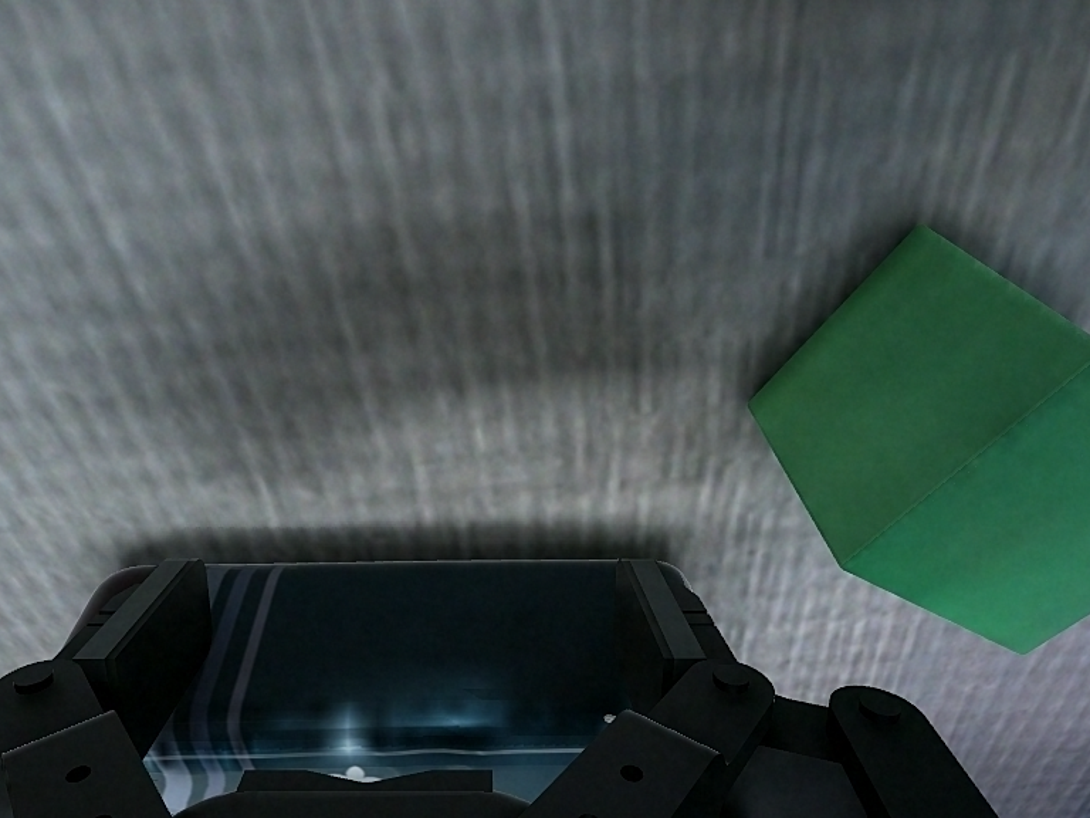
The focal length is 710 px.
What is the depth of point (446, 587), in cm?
17.7
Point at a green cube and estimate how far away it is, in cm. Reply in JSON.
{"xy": [1024, 507], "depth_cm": 11.5}
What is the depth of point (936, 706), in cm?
23.4
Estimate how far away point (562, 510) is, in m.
0.184
